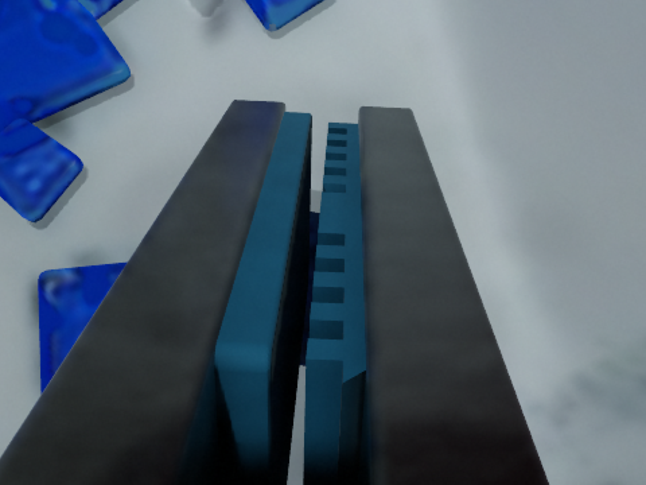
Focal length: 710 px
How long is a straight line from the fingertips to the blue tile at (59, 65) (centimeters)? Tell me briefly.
The separation between the fingertips and the blue tile at (59, 65) measures 3.9 cm.

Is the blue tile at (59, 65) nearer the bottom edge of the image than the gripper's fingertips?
No.

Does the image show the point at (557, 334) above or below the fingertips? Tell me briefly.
The point at (557, 334) appears below the fingertips in the image.

